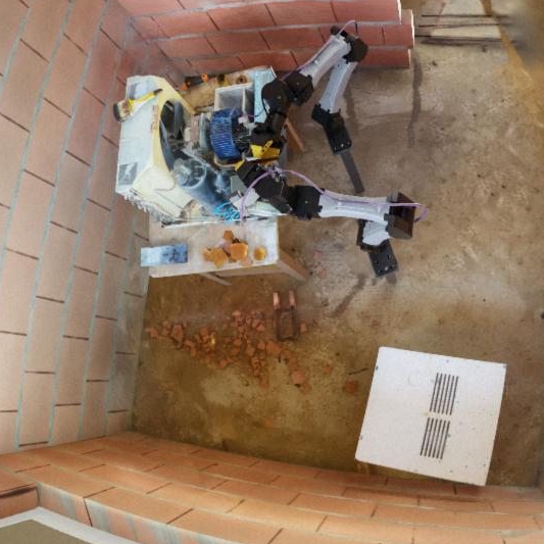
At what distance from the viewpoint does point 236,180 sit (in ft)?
5.23

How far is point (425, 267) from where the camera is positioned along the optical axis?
2326 millimetres

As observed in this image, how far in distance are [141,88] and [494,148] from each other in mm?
1640

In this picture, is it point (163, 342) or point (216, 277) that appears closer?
point (216, 277)

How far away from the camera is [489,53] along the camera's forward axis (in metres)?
2.38

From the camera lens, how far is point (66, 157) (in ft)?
6.56

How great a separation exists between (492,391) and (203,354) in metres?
1.38

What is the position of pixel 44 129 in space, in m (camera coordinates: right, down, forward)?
(-0.881, -0.538, 1.846)

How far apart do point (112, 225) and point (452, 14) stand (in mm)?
2060

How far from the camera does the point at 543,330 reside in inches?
83.47

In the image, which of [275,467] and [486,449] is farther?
[275,467]

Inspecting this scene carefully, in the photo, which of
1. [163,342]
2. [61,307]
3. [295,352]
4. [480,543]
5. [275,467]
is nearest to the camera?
[480,543]

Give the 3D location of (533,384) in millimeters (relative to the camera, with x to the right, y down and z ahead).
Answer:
(1146, 511, 2096)

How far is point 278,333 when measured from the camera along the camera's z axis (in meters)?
2.45

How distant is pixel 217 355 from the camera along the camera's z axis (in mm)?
2547

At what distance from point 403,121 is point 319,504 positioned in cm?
178.8

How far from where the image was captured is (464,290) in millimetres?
2256
